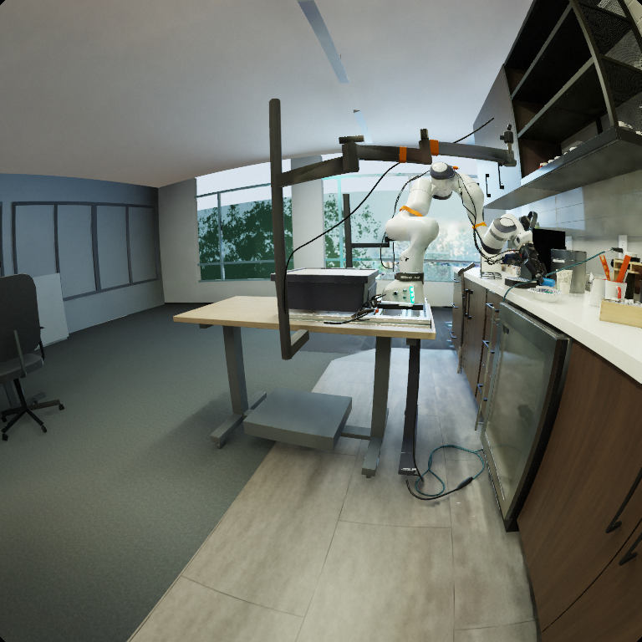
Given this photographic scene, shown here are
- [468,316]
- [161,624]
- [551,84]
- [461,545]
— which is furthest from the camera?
[468,316]

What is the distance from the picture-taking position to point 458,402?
1.99 metres

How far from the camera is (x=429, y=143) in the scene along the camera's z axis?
61.0 centimetres

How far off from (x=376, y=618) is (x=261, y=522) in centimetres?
61.3

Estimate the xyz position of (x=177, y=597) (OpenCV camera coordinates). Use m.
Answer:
(-0.484, 0.933, 0.672)

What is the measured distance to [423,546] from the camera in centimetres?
91.0

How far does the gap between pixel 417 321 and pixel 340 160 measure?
686 millimetres

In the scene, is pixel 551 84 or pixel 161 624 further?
pixel 551 84

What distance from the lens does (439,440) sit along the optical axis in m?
1.59

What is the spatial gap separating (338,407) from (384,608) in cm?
112.4

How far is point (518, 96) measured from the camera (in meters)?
1.33

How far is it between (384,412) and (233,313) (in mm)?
892

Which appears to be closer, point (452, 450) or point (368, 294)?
point (368, 294)

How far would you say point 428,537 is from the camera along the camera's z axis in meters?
0.95

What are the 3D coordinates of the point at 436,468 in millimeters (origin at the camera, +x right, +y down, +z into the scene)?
(578, 736, 1356)

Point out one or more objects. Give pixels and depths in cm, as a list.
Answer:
- cabinet door (477, 339): 188.7 cm
- open shelf (592, 169): 91.0 cm

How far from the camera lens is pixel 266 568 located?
0.85m

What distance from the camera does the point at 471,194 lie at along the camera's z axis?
1.20 m
